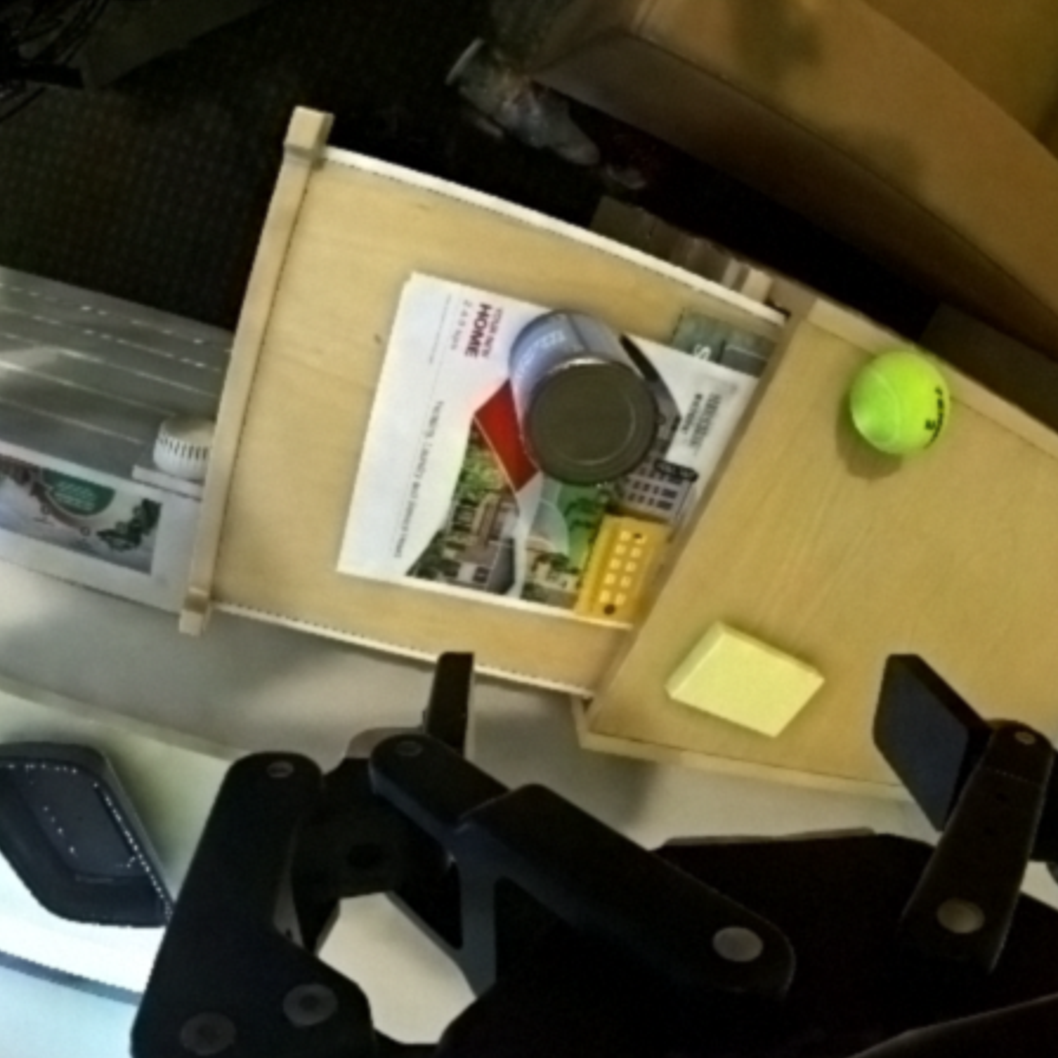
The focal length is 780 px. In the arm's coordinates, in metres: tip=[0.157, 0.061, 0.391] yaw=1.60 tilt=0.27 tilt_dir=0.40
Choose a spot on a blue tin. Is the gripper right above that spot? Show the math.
Blue tin: at (593, 430)
Spot straight below the gripper: (527, 297)
Error right in the image ~ 0.027 m
Error up in the image ~ -0.047 m
Image right, in the arm's axes = (cos(yaw), sin(yaw)) = (cos(1.60), sin(1.60)) = (-0.029, 1.000)
Image up, in the arm's axes = (-sin(yaw), cos(yaw)) = (-1.000, -0.029)
Move = error right * image right + error up * image up = 0.027 * (-0.029, 1.000) + (-0.047) * (-1.000, -0.029) = (0.046, 0.028) m
New position = tip + move = (0.157, 0.061) + (0.046, 0.028) = (0.203, 0.089) m
Distance to move = sqrt(0.046**2 + 0.028**2) = 0.054 m
Lined up (within 0.02 m)? 0.054 >= 0.02, so no
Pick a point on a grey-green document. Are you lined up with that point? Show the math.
Grey-green document: at (707, 343)
Spot straight below the gripper: (527, 297)
Error right in the image ~ 0.120 m
Error up in the image ~ -0.027 m
Image right, in the arm's axes = (cos(yaw), sin(yaw)) = (cos(1.60), sin(1.60)) = (-0.029, 1.000)
Image up, in the arm's axes = (-sin(yaw), cos(yaw)) = (-1.000, -0.029)
Move = error right * image right + error up * image up = 0.120 * (-0.029, 1.000) + (-0.027) * (-1.000, -0.029) = (0.024, 0.121) m
New position = tip + move = (0.157, 0.061) + (0.024, 0.121) = (0.181, 0.182) m
Distance to move = sqrt(0.024**2 + 0.121**2) = 0.123 m
Lined up (within 0.02 m)? 0.123 >= 0.02, so no
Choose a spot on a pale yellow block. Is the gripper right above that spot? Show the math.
Pale yellow block: at (752, 674)
Spot straight below the gripper: (527, 297)
Error right in the image ~ 0.175 m
Error up in the image ~ -0.269 m
Image right, in the arm's axes = (cos(yaw), sin(yaw)) = (cos(1.60), sin(1.60)) = (-0.029, 1.000)
Image up, in the arm's axes = (-sin(yaw), cos(yaw)) = (-1.000, -0.029)
Move = error right * image right + error up * image up = 0.175 * (-0.029, 1.000) + (-0.269) * (-1.000, -0.029) = (0.264, 0.183) m
New position = tip + move = (0.157, 0.061) + (0.264, 0.183) = (0.421, 0.244) m
Distance to move = sqrt(0.264**2 + 0.183**2) = 0.321 m
Lined up (within 0.02 m)? 0.321 >= 0.02, so no
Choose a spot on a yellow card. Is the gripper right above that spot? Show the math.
Yellow card: at (615, 546)
Spot straight below the gripper: (527, 297)
Error right in the image ~ 0.068 m
Error up in the image ~ -0.181 m
Image right, in the arm's axes = (cos(yaw), sin(yaw)) = (cos(1.60), sin(1.60)) = (-0.029, 1.000)
Image up, in the arm's axes = (-sin(yaw), cos(yaw)) = (-1.000, -0.029)
Move = error right * image right + error up * image up = 0.068 * (-0.029, 1.000) + (-0.181) * (-1.000, -0.029) = (0.179, 0.073) m
New position = tip + move = (0.157, 0.061) + (0.179, 0.073) = (0.336, 0.134) m
Distance to move = sqrt(0.179**2 + 0.073**2) = 0.193 m
Lined up (within 0.02 m)? 0.193 >= 0.02, so no
